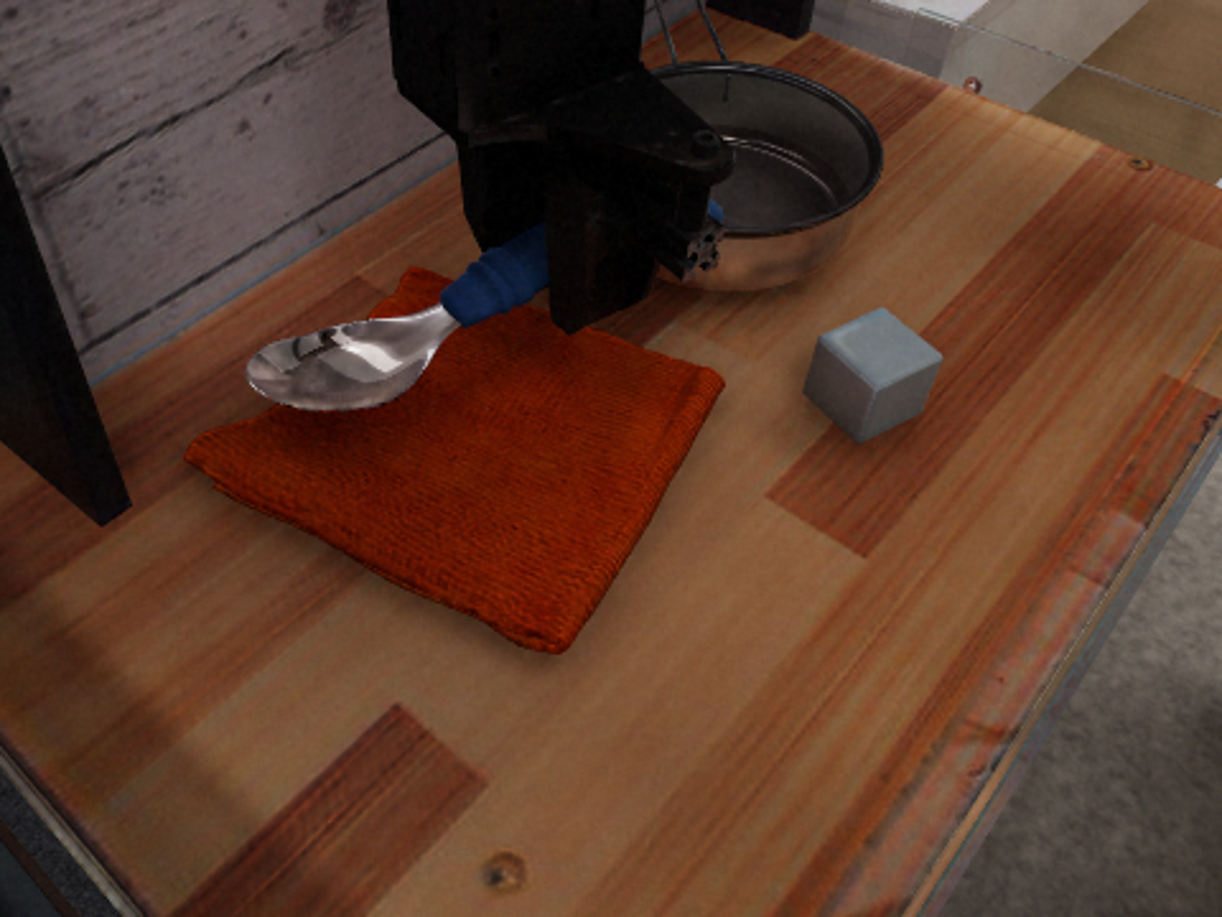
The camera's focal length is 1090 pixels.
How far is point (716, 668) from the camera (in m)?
0.259
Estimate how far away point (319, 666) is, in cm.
26.1
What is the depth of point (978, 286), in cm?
34.8
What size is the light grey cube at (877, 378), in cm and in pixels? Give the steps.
Real size ≈ 3.5 cm
Endpoints: (827, 332), (915, 414)
Apparent size = √((915 − 827)² + (414 − 332)²) = 120 px
